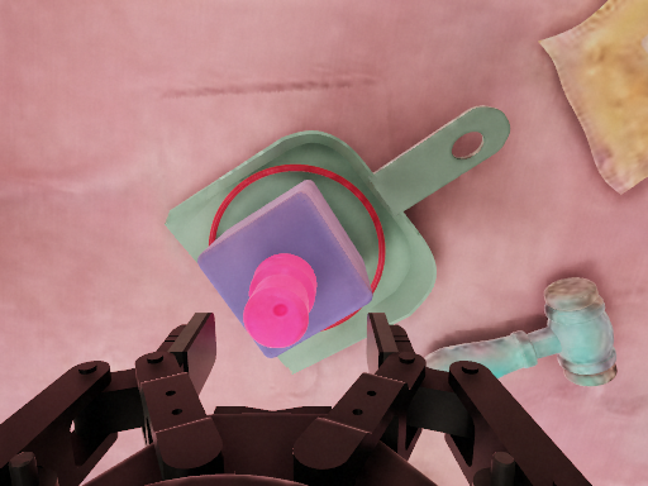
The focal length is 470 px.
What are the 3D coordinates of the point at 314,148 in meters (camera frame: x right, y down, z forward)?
(-0.006, -0.059, 0.292)

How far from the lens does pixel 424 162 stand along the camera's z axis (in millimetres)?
265

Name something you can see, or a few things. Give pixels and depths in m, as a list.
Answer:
- green dustpan [414, 165]: 0.266 m
- turquoise toy hammer [570, 337]: 0.293 m
- small pink cylinder [281, 298]: 0.195 m
- red ring [377, 225]: 0.297 m

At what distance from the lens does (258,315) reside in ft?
0.642

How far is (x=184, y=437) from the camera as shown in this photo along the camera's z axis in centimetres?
9.8

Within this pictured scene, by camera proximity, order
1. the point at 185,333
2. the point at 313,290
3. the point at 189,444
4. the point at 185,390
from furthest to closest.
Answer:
the point at 313,290 → the point at 185,333 → the point at 185,390 → the point at 189,444

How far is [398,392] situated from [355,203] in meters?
0.193

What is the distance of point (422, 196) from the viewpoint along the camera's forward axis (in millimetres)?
272

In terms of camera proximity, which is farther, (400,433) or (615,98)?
(615,98)

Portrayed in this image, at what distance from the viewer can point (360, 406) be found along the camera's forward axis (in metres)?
0.113

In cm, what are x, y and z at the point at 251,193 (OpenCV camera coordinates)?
(-4.6, -3.2, 29.8)

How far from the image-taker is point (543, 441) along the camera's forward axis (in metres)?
0.109

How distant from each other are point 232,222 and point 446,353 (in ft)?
0.542

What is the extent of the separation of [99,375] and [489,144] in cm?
21.8

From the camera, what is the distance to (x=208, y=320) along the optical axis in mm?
181

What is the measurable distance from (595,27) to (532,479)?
0.269 metres

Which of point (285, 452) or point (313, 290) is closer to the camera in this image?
point (285, 452)

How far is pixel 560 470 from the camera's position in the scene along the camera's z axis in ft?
0.326
